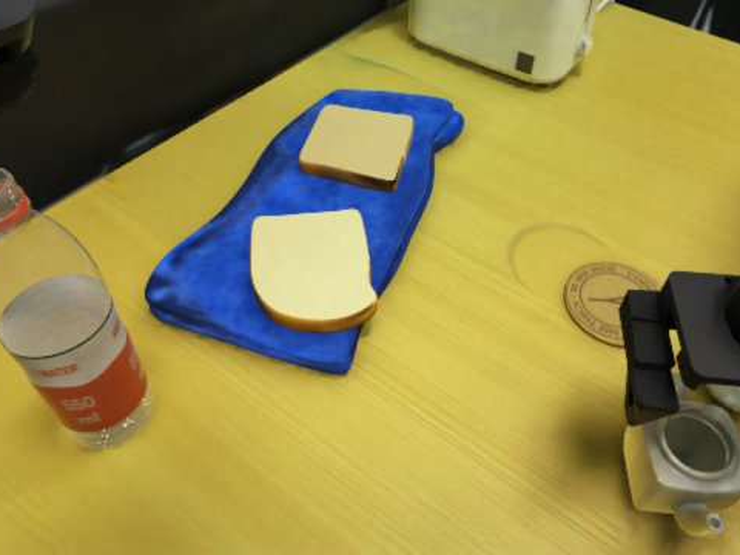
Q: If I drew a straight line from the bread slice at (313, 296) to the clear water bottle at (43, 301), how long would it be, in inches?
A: approximately 7.8 inches
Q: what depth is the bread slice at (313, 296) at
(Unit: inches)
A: approximately 18.7 inches
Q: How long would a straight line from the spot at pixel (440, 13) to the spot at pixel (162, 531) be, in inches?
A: approximately 25.1 inches
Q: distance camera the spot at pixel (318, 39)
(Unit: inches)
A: approximately 30.8 inches
